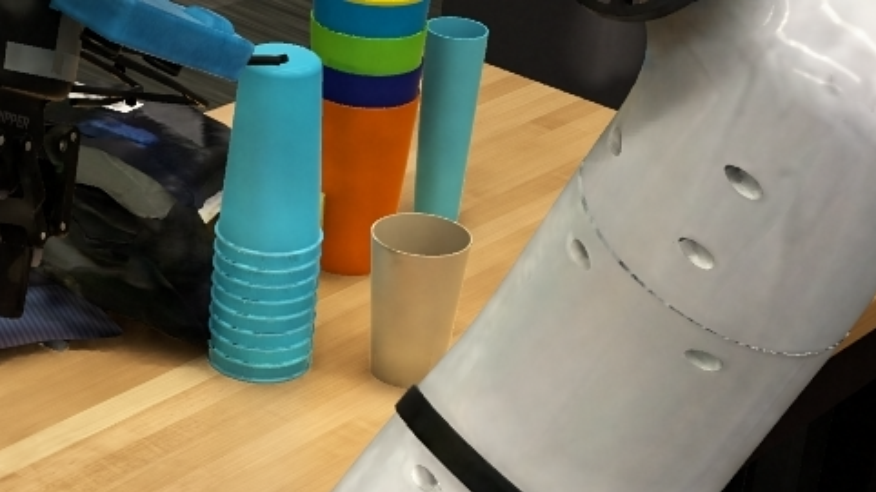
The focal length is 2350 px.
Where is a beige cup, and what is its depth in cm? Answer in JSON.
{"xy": [400, 311], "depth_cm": 165.2}
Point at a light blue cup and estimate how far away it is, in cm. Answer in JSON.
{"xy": [273, 120], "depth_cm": 158.5}
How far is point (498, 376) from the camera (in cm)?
82.6
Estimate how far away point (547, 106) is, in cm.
219.4
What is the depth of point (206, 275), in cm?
173.7
